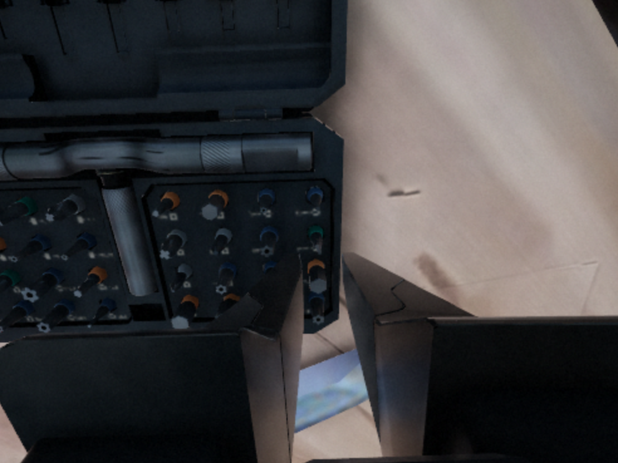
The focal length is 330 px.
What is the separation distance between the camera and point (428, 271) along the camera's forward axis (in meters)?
0.159

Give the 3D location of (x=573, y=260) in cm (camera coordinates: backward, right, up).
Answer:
(-16.0, 12.2, -1.4)

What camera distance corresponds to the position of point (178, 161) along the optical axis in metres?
0.112

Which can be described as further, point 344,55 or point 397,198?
point 397,198

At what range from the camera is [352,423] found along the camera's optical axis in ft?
0.645

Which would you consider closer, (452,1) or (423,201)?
(452,1)

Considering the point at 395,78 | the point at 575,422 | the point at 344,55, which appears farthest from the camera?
the point at 395,78

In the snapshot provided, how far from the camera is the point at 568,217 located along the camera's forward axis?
0.496 feet

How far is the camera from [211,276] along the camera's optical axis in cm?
13.5

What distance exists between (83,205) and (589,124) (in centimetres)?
19.5

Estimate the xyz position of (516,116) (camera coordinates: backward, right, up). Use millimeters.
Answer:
(-134, 79, 44)

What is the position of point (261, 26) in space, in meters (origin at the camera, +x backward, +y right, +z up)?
(-0.110, -0.015, 0.065)

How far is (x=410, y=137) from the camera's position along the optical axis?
0.443ft

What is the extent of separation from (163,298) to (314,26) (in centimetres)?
11.5

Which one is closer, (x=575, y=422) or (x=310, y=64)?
(x=575, y=422)

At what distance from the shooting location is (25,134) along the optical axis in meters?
0.110

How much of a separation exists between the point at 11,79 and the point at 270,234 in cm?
9.9

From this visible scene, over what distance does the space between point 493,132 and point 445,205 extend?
0.032 metres

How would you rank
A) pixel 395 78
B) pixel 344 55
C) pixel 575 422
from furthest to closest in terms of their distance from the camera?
1. pixel 395 78
2. pixel 344 55
3. pixel 575 422

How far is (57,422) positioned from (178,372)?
1.7 cm

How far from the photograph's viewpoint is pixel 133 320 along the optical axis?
0.140 m

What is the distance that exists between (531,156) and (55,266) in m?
0.197

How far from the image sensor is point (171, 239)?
12.0 centimetres
